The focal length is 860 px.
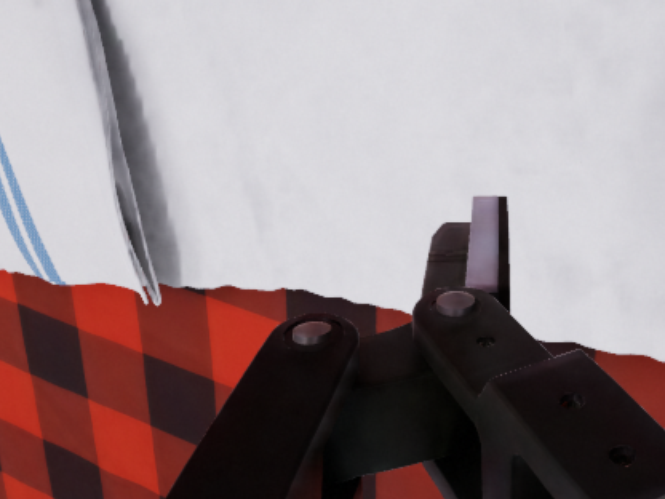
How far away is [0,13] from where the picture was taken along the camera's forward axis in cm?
32.0

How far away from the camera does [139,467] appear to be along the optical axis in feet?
1.468

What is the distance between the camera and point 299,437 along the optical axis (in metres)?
0.098

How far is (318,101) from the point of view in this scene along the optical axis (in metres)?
0.279

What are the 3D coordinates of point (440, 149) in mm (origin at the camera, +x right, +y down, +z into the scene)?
(33, -30, 259)

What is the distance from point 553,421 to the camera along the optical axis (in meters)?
0.089

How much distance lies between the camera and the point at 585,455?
8.4 centimetres

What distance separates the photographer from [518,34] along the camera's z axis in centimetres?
22.5

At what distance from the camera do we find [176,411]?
1.345 feet

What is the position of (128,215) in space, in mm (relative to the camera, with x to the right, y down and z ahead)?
(-74, -15, 348)

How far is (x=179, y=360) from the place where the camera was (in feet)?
1.287
